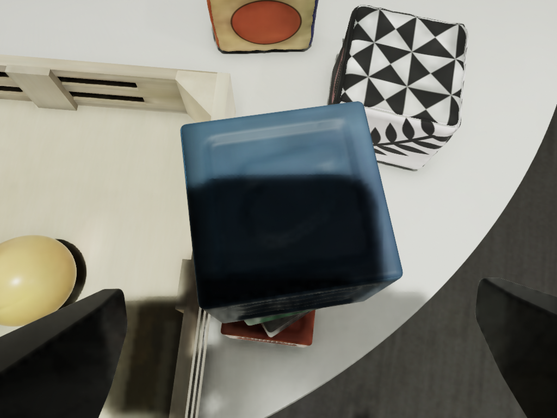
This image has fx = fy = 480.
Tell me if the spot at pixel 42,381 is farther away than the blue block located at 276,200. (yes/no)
No.

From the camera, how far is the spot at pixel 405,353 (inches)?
Approximately 39.6 inches.

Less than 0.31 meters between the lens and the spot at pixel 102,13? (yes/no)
No.

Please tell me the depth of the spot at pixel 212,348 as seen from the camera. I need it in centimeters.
About 32.2 centimeters.

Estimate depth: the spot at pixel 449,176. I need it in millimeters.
I'd estimate 361 millimeters.

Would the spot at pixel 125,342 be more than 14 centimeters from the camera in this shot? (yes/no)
Yes.

